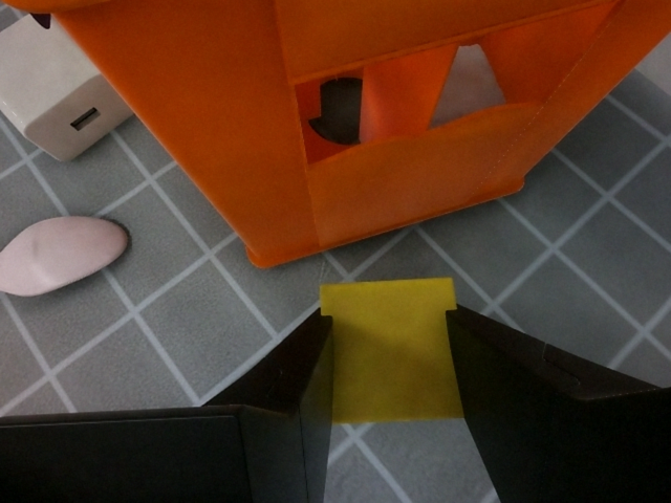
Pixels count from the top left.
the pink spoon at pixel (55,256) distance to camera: 155 mm
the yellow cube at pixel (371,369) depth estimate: 94 mm
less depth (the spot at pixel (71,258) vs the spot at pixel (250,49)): the spot at pixel (250,49)
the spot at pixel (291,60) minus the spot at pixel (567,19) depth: -59 mm
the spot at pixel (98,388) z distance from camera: 153 mm
